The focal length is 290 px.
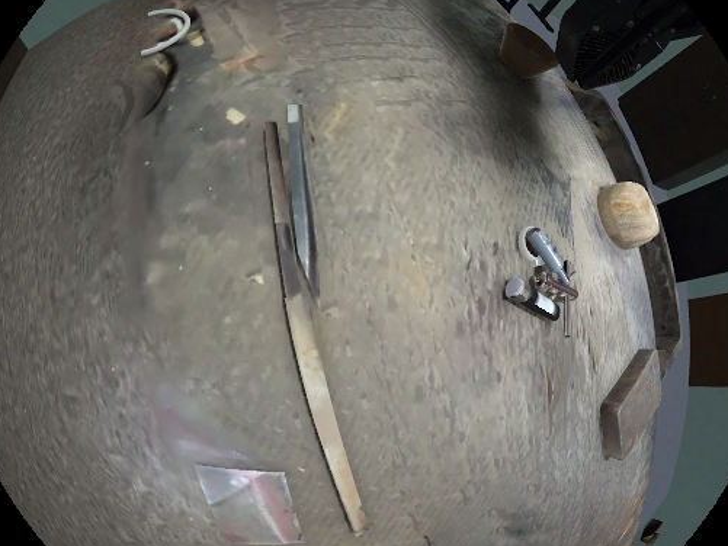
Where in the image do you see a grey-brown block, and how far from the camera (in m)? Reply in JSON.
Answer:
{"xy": [638, 388], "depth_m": 0.140}

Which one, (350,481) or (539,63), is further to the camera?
(539,63)

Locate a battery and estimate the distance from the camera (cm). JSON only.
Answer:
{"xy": [532, 301], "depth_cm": 13.7}

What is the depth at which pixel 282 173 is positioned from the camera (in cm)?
12.8

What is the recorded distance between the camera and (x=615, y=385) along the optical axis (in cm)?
15.5

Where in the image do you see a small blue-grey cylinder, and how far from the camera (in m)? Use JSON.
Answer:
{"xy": [554, 256], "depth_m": 0.139}

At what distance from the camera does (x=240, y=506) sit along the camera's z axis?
0.098 meters

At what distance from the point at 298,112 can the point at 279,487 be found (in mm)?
190

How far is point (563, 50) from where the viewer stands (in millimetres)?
115

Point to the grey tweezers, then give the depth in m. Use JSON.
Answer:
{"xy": [307, 225], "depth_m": 0.128}

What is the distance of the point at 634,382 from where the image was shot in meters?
0.142

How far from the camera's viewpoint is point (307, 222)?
128 millimetres

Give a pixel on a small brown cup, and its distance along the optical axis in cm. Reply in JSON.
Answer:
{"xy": [529, 64], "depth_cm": 17.3}

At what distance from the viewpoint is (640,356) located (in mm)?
161

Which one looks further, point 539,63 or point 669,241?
point 669,241

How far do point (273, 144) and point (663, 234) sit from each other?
559 mm

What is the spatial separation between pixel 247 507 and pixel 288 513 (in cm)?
2.0

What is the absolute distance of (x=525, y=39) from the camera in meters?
0.181

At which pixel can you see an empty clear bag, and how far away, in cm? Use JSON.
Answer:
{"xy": [268, 506], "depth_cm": 10.1}

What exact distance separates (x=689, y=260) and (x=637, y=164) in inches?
7.58

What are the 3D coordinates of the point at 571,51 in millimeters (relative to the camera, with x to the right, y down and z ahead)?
(125, -134, 105)

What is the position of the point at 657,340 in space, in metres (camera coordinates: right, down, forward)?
(0.512, 0.118, 0.308)

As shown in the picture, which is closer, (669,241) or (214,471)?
(214,471)
